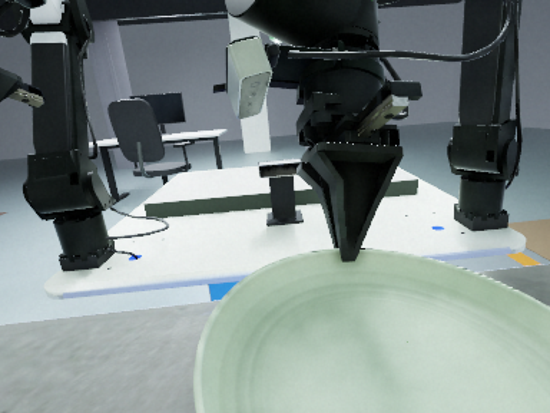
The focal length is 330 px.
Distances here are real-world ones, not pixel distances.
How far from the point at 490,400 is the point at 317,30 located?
0.235 metres

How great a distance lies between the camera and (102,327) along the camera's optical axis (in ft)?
1.169

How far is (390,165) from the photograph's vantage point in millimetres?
220

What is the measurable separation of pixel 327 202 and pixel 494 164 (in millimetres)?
314

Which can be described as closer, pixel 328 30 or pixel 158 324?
pixel 328 30

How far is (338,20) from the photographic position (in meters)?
0.223

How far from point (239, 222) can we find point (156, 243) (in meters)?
0.144

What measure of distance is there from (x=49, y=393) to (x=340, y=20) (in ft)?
1.185

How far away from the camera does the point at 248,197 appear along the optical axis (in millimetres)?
669

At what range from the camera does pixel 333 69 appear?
0.741 ft

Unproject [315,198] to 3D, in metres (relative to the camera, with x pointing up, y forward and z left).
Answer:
(0.016, 0.670, -0.085)

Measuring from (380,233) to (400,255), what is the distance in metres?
0.282

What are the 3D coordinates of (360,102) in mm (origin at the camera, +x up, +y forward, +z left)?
(71, 223, -59)

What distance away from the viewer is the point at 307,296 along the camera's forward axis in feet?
0.709

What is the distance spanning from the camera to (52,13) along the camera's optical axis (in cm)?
48.4

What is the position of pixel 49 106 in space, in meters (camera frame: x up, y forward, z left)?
(0.132, 0.458, 0.298)

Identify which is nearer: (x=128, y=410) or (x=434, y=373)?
(x=434, y=373)

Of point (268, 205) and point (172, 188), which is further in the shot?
point (172, 188)

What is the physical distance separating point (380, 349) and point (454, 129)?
15.14 inches

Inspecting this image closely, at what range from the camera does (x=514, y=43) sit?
0.393 meters

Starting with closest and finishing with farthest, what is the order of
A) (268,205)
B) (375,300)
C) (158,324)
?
(375,300) → (158,324) → (268,205)

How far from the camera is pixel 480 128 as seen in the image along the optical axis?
1.387 ft

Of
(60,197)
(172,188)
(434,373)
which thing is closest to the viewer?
(434,373)
